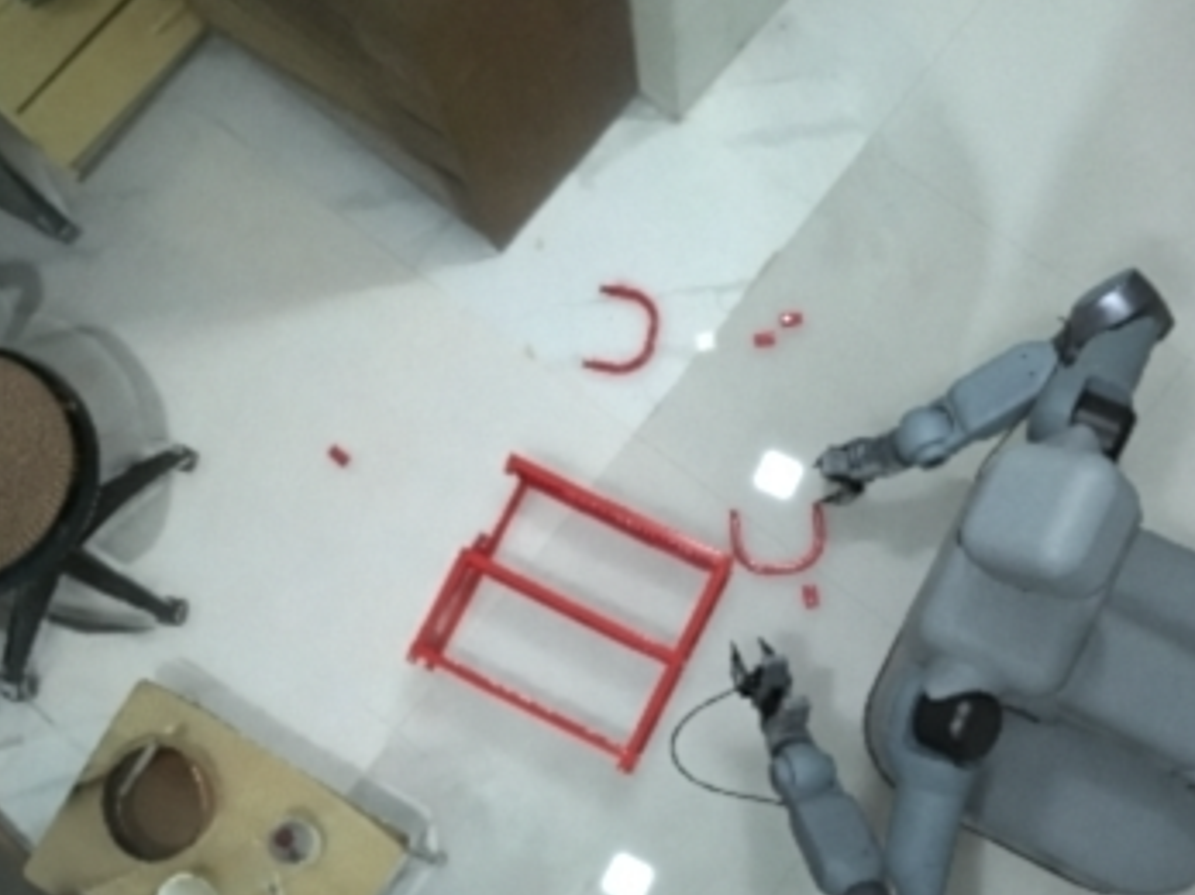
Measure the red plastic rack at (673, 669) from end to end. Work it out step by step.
Physical size ≈ 45.5 cm
Edge pixels: (458, 555), (684, 668)
Size in pixels = sqrt((684 - 458)^2 + (668 - 555)^2) = 253 px
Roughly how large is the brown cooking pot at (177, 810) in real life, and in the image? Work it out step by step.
Physical size ≈ 19.4 cm
Edge pixels: (117, 843), (199, 761)
Size in pixels = sqrt((199 - 117)^2 + (843 - 761)^2) = 116 px
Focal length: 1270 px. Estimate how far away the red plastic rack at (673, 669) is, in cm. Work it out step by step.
Distance from the camera = focal length * physical size / size in pixels = 1270 * 45.5 / 253 = 228.4 cm
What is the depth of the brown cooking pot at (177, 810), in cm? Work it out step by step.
Distance from the camera = focal length * physical size / size in pixels = 1270 * 19.4 / 116 = 212.4 cm
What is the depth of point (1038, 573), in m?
1.329
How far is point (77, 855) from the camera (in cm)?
220.2
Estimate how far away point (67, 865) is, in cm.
220.1
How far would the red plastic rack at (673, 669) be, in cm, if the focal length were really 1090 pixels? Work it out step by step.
Distance from the camera = focal length * physical size / size in pixels = 1090 * 45.5 / 253 = 196.0 cm
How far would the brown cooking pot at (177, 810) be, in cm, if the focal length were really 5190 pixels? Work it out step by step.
Distance from the camera = focal length * physical size / size in pixels = 5190 * 19.4 / 116 = 868.0 cm
